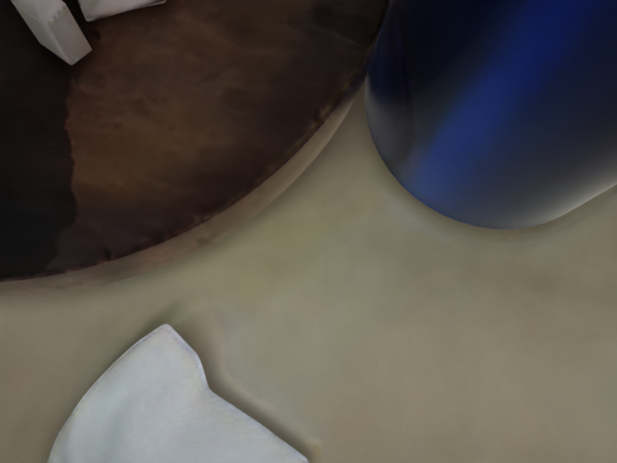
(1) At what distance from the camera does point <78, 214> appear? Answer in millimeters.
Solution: 213
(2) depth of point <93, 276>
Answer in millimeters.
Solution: 226
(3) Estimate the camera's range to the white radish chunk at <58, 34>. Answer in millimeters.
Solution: 206
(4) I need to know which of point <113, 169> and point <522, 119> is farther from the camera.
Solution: point <113, 169>
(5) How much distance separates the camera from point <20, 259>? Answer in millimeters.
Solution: 209
